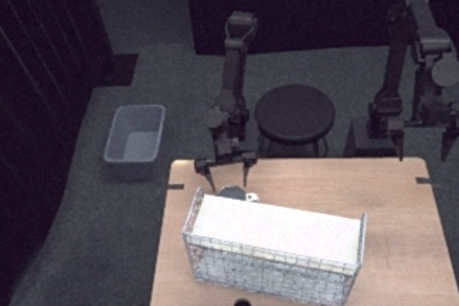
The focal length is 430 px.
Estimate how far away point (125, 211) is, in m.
2.209
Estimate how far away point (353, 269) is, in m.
0.962
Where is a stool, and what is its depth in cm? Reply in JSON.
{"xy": [310, 111], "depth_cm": 183.9}
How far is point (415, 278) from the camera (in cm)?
114.3
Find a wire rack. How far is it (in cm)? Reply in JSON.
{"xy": [278, 234], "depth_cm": 103.7}
